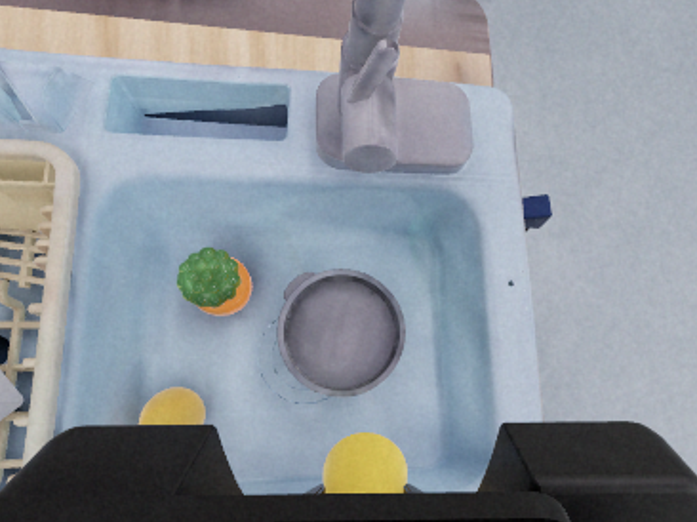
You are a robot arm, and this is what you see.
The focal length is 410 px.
Question: I'm curious how long the grey faucet knob at <376, 141> is.
Answer: 5 centimeters.

Question: Can the hand, opened 2 centimeters, get around the carrot at <210, 273>? Answer yes or no.
Answer: No.

Question: The carrot at <210, 273> and the grey faucet knob at <376, 141>: distance?
Answer: 11 centimeters.

Question: i wonder if the grey faucet knob at <376, 141> is wider than 1 centimeter
Answer yes or no.
Answer: Yes.

